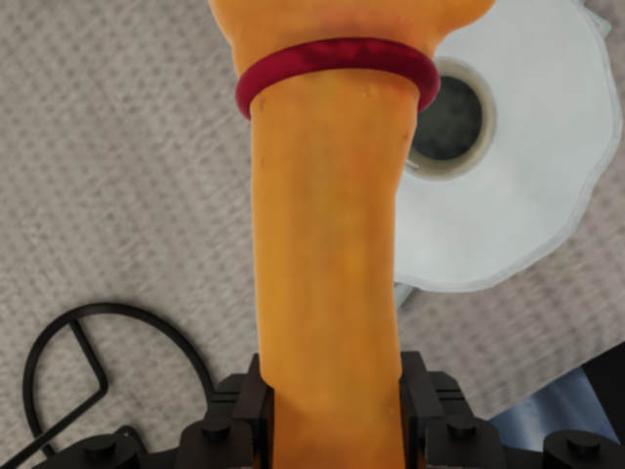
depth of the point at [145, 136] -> 0.378 m
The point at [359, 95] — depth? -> 0.137 m
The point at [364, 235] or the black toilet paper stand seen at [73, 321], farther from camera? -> The black toilet paper stand seen at [73, 321]
